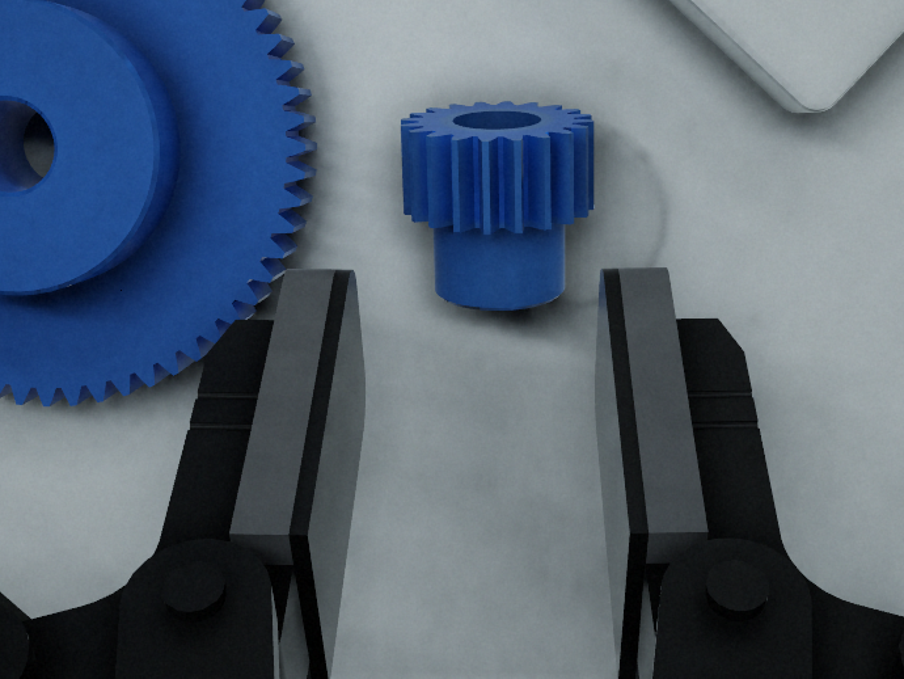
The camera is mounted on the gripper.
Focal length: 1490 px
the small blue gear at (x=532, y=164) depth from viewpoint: 164 millimetres
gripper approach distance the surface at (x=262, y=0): 49 millimetres
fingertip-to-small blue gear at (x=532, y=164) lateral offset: 6 millimetres to the right
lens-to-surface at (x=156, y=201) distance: 168 millimetres
